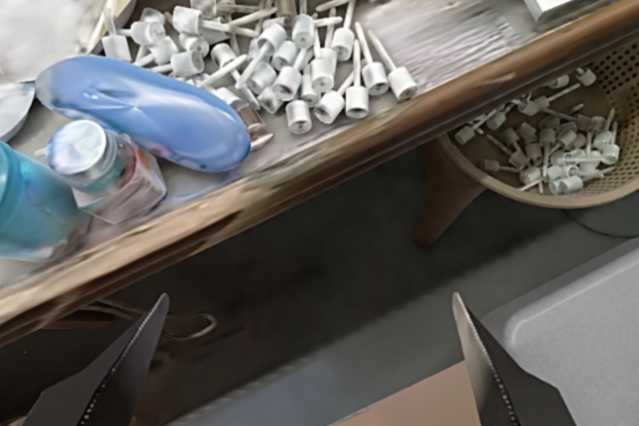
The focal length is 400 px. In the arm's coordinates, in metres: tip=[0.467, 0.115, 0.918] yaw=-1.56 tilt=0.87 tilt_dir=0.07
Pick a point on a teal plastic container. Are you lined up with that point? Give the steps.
Teal plastic container: at (58, 218)
Spot straight below the gripper: (356, 319)
Gap right in the picture: about -0.212 m
Gap up in the picture: about 0.065 m
Picture right, in the arm's axes = (cos(yaw), sin(yaw)) = (cos(-1.56), sin(-1.56)) = (0.011, -1.000)
Picture up, in the arm's axes = (-sin(yaw), cos(yaw)) = (1.000, 0.011)
Move = gap right * picture right + gap up * picture up = -0.212 * (0.011, -1.000) + 0.065 * (1.000, 0.011) = (0.063, 0.213) m
Goal = tip + move = (0.467, 0.115) + (0.063, 0.213) = (0.530, 0.328) m
Length of the move = sqrt(0.063^2 + 0.213^2) = 0.222 m
Lined up (within 0.02 m)? 0.222 >= 0.02, so no
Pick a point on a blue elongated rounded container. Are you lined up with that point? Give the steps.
Blue elongated rounded container: at (106, 100)
Spot straight below the gripper: (356, 319)
Gap right in the picture: about -0.178 m
Gap up in the picture: about 0.154 m
Picture right, in the arm's axes = (cos(yaw), sin(yaw)) = (cos(-1.56), sin(-1.56)) = (0.011, -1.000)
Picture up, in the arm's axes = (-sin(yaw), cos(yaw)) = (1.000, 0.011)
Move = gap right * picture right + gap up * picture up = -0.178 * (0.011, -1.000) + 0.154 * (1.000, 0.011) = (0.152, 0.180) m
Goal = tip + move = (0.467, 0.115) + (0.152, 0.180) = (0.619, 0.295) m
Length of the move = sqrt(0.152^2 + 0.180^2) = 0.236 m
Lined up (within 0.02 m)? 0.236 >= 0.02, so no
